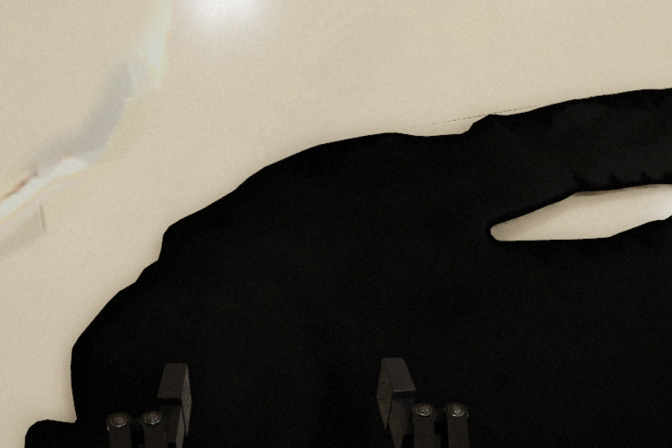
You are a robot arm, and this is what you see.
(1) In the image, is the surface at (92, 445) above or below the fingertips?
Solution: Below
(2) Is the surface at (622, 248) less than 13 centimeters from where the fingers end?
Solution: No
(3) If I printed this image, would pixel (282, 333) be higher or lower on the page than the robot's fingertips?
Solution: Higher
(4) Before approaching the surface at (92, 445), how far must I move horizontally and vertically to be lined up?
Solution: 8 centimeters left, then 6 centimeters down
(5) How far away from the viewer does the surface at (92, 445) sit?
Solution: Roughly 21 centimeters
